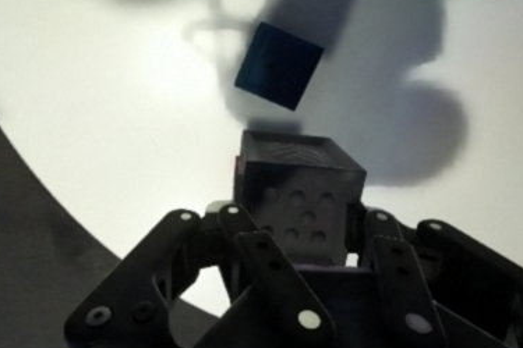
From this photo, how wide is the dark blue block @ (286, 77)?
Approximately 54 millimetres.
Tell me how far into the scene the dark blue block @ (286, 77) sits, measured from the camera.
Approximately 246 millimetres.
